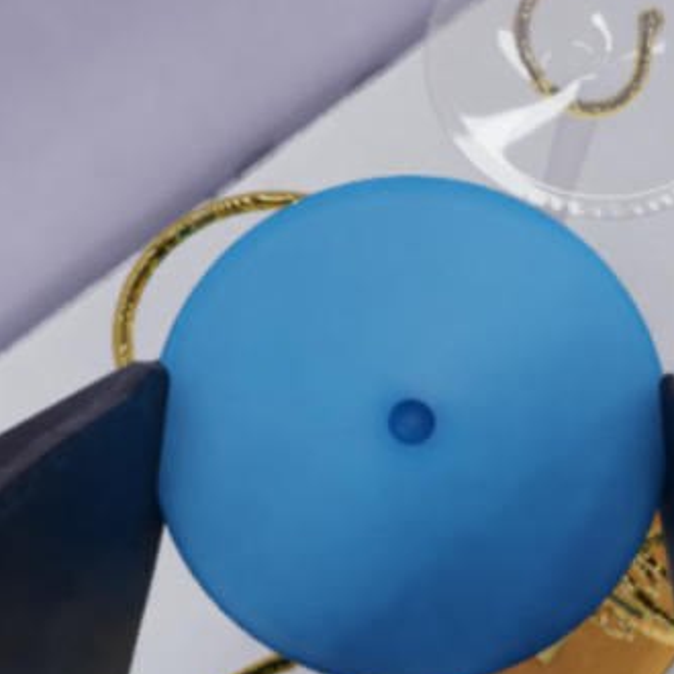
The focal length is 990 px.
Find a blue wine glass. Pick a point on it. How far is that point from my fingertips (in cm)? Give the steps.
Where the fingertips would meet: at (411, 358), depth ≈ 14.3 cm
Blue wine glass: at (460, 436), depth ≈ 14.7 cm
Ahead = object depth − fingertip depth = 14.7 − 14.3 = 0.4 cm
Right of the fingertips ≈ 0.7 cm
Down from the fingertips ≈ 1.1 cm
Total distance = √(ahead² + right² + down²) = √(0.4² + 0.7² + 1.1²) = 1.4 cm
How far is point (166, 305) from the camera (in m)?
0.547
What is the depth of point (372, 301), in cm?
14.9
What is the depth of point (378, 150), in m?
0.586
